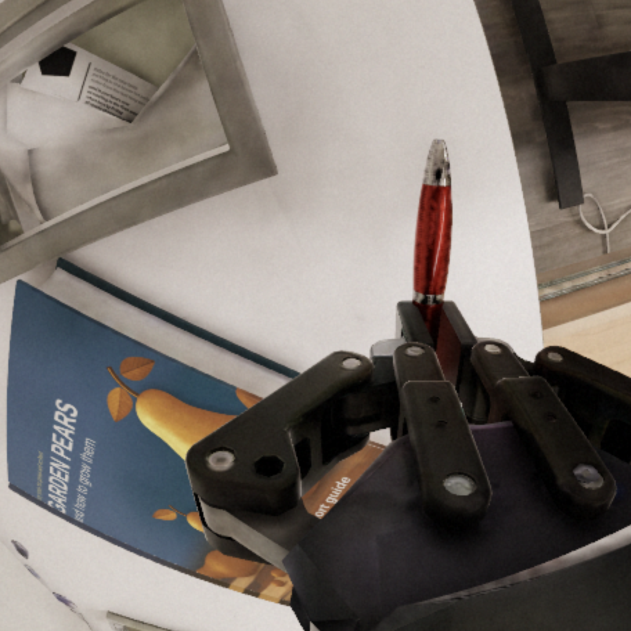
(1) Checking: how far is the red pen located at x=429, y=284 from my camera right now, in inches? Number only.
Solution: 5.9
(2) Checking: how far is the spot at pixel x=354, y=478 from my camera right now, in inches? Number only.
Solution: 9.4
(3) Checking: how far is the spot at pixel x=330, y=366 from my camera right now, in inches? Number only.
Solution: 4.6
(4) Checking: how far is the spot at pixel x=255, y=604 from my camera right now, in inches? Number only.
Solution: 15.1
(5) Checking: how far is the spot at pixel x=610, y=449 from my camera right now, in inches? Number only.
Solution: 4.1
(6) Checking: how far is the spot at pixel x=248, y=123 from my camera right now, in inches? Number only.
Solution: 8.0
